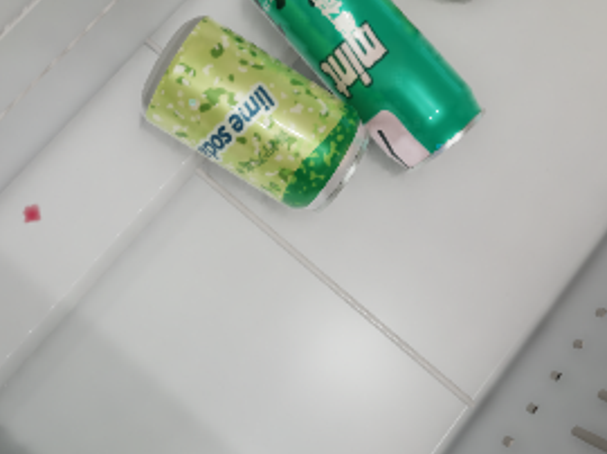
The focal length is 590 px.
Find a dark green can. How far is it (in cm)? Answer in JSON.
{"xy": [378, 52], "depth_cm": 31.2}
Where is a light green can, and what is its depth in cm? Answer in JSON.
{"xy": [234, 124], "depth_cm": 29.4}
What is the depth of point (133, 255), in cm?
35.0
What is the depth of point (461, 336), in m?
0.344
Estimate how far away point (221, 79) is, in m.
0.291
